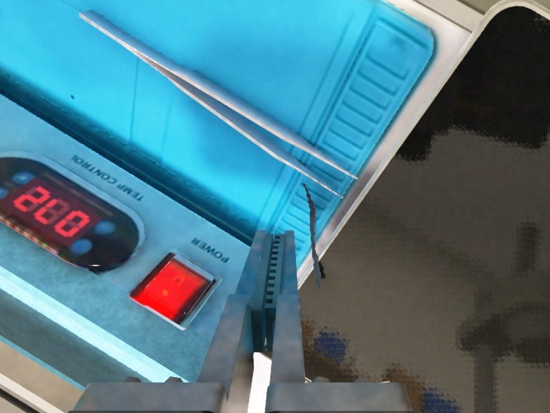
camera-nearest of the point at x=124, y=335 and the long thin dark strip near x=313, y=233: point at x=124, y=335
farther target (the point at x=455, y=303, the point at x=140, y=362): point at x=455, y=303
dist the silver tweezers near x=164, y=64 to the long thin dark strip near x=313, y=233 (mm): 100
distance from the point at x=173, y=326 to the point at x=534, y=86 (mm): 154
